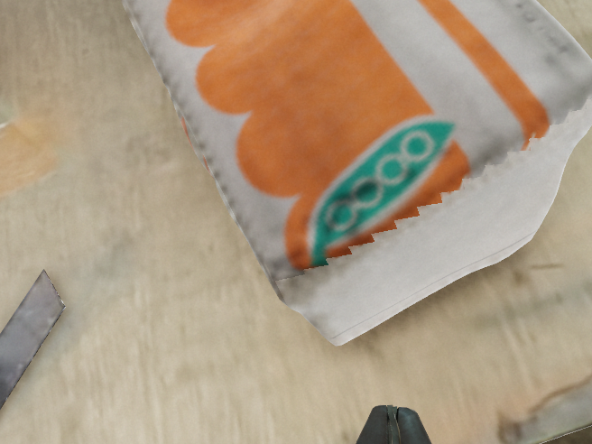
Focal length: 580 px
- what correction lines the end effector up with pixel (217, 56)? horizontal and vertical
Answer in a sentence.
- To face pixel (217, 56) head-on, the hand should translate 1.8 inches left and 2.0 inches up.
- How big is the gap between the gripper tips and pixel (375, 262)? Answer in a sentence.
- The separation between the fingertips and pixel (375, 262) measures 1.9 inches.
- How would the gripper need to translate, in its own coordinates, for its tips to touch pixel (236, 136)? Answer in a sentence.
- In the end effector's own frame, reaching pixel (236, 136) takes a move of 1.5 inches left, 1.4 inches up and 2.2 inches forward.
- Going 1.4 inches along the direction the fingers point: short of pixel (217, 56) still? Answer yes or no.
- Yes.
